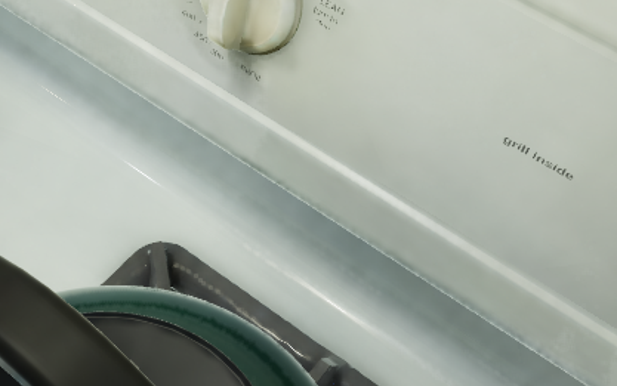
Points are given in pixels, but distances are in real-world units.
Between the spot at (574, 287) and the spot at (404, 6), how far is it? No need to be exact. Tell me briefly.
Roughly 5 inches in a straight line.
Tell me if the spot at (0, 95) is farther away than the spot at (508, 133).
yes
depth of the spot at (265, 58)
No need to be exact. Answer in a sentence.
The camera is 16 inches from the spot at (265, 58).
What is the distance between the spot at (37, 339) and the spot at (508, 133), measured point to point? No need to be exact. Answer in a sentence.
I'd say 8 inches.
